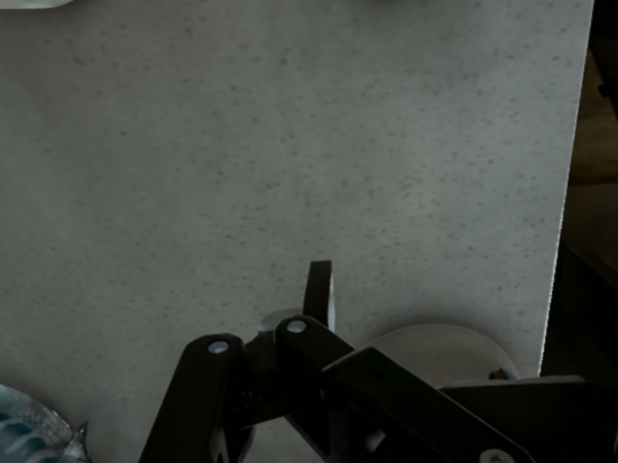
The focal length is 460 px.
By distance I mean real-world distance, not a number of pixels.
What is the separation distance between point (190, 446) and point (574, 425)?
7.0cm

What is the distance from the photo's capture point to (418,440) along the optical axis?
0.075m

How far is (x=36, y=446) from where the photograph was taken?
1.487 ft

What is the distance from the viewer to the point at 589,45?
3.434 ft

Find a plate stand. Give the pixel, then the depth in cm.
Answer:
(79, 460), 47.5 cm

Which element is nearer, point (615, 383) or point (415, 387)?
point (415, 387)

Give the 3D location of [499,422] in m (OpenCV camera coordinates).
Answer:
(0.036, 0.036, 0.085)

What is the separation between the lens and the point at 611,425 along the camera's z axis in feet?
0.265

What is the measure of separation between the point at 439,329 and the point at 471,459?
0.306 metres

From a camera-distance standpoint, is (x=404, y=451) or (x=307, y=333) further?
(x=307, y=333)

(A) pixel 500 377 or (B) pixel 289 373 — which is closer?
(B) pixel 289 373

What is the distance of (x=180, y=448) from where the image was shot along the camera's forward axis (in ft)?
0.276

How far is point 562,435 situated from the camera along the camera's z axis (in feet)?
0.263

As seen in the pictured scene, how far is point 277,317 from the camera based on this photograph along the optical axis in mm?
131

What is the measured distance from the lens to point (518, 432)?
82 millimetres

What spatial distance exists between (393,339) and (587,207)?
0.912 metres

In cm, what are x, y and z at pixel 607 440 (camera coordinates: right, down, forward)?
(5.3, 3.7, 7.8)

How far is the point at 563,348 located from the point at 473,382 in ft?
2.374
